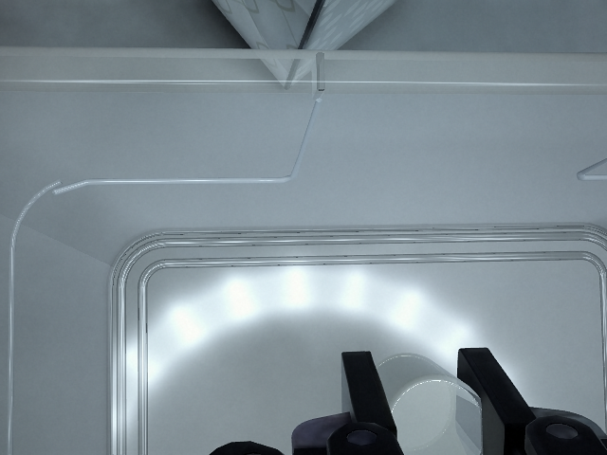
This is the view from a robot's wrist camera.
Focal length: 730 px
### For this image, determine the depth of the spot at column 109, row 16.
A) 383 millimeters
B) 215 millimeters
B

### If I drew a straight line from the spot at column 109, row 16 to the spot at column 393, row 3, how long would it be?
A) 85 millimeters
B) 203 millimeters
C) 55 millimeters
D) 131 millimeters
A

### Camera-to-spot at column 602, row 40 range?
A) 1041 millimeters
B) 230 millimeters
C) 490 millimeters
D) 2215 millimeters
B

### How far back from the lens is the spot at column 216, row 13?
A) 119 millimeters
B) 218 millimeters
B

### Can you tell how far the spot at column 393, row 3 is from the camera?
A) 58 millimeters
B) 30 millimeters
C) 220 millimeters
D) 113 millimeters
C

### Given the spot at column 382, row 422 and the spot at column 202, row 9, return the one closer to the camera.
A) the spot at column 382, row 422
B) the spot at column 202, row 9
A

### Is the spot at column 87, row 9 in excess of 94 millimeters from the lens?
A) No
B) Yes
B

